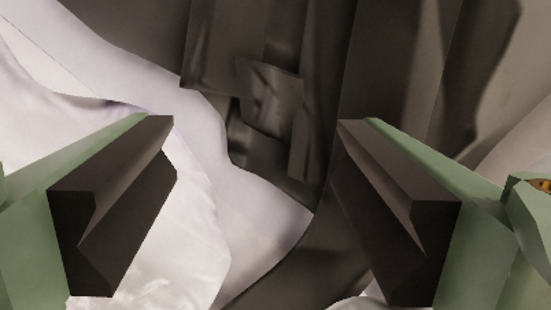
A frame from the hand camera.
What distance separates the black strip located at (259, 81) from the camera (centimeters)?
14.2 cm
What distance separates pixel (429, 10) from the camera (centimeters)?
11.3 cm
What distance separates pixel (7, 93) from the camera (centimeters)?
9.2 cm
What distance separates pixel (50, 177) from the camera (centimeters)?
4.9 cm
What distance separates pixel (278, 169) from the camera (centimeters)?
16.7 cm
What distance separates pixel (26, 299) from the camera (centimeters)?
4.3 cm
